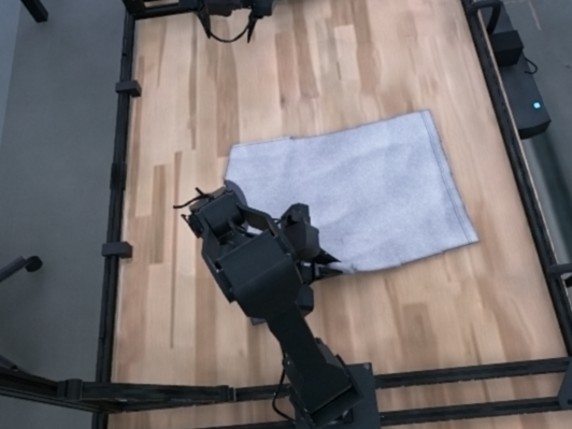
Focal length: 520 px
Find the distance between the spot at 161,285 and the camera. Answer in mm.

944mm

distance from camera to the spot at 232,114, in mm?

1086mm

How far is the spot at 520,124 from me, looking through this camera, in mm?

1112mm

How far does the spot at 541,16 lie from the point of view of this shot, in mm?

2037mm

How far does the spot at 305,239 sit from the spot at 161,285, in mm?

327mm

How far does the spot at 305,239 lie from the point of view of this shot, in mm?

757mm

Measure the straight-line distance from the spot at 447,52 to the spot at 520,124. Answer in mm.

219mm

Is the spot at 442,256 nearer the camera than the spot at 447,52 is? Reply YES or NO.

YES

